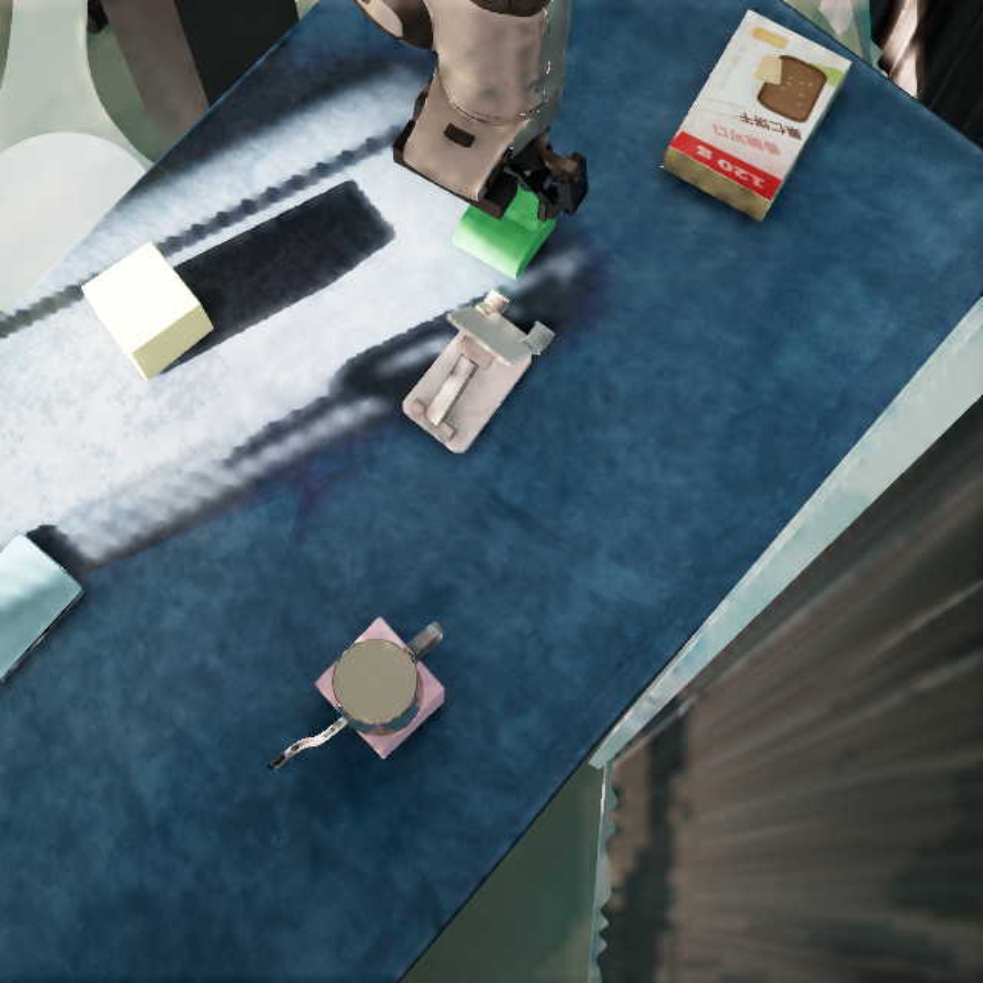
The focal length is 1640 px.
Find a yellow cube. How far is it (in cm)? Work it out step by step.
Pixel: (137, 303)
Edges: (115, 264), (182, 354)
Apparent size = √((182 − 115)² + (354 − 264)²) = 112 px
True size ≈ 9.8 cm
Distance from the camera = focal length × true size / apparent size = 1640 × 9.8 / 112 = 143.5 cm
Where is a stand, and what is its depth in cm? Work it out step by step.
Pixel: (450, 398)
Edges: (422, 427), (505, 319)
Apparent size = √((505 − 422)² + (427 − 319)²) = 136 px
True size ≈ 11.6 cm
Distance from the camera = focal length × true size / apparent size = 1640 × 11.6 / 136 = 139.9 cm
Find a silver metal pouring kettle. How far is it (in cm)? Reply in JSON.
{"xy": [378, 687], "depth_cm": 120.1}
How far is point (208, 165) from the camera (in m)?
1.455
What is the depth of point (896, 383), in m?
1.413
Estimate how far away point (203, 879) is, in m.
1.309
